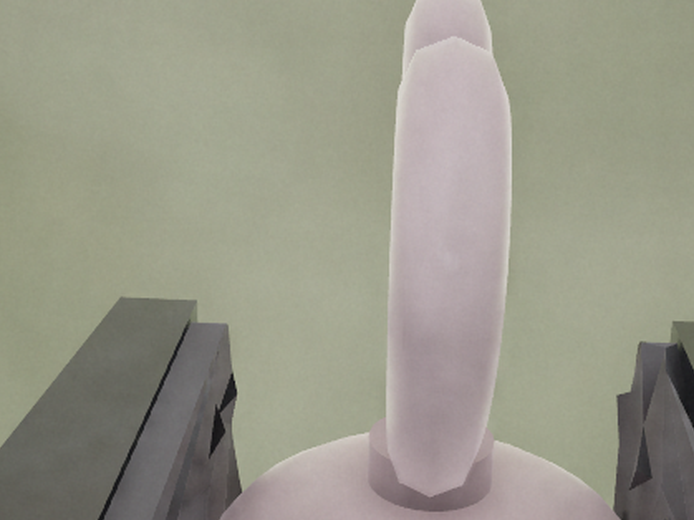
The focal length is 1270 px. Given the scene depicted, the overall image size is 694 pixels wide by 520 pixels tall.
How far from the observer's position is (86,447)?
0.184ft

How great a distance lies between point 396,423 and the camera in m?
0.049

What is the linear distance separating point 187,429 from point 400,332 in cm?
1.9

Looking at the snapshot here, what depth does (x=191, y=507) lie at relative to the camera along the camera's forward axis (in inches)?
2.27

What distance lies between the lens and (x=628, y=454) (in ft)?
0.226

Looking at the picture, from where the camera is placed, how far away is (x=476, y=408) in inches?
1.83

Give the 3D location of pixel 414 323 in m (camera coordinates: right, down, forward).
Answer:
(0.002, 0.002, 0.043)

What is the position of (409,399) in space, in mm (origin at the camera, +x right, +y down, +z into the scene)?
(2, 5, 46)

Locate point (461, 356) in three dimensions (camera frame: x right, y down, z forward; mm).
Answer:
(4, 3, 44)

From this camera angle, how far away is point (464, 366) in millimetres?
44

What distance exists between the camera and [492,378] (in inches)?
1.84

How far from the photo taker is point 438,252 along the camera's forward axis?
4.2 centimetres

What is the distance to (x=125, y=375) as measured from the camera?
6.3cm
